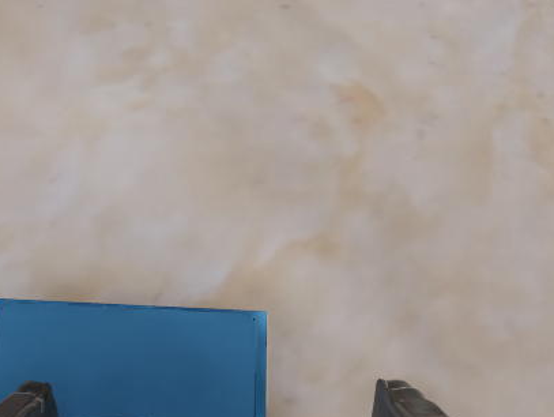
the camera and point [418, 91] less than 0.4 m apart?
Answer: yes
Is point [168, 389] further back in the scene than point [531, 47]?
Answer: no
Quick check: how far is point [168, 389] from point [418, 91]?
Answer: Close to 0.145 m.
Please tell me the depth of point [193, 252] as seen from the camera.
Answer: About 0.243 m from the camera.
